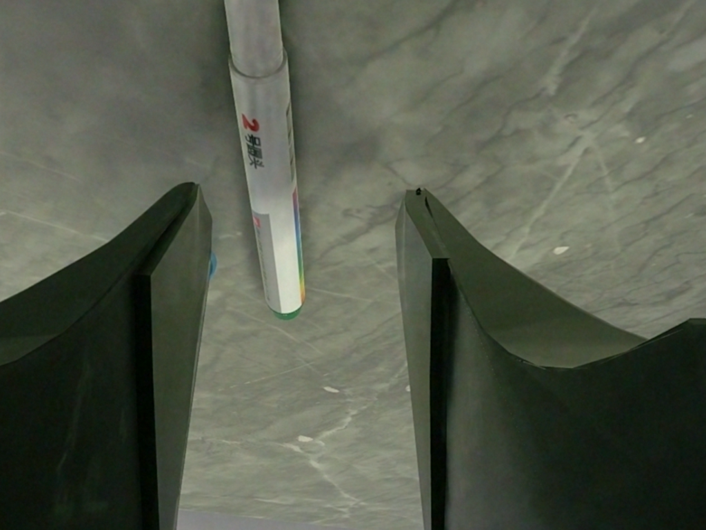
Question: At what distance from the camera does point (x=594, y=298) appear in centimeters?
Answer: 23.0cm

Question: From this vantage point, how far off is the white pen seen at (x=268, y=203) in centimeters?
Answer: 15.7cm

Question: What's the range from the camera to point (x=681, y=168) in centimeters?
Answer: 16.9cm

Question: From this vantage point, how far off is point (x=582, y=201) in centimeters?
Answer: 18.0cm

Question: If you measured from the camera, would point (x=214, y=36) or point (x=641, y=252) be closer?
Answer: point (x=214, y=36)

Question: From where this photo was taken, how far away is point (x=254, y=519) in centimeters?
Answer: 64.4cm

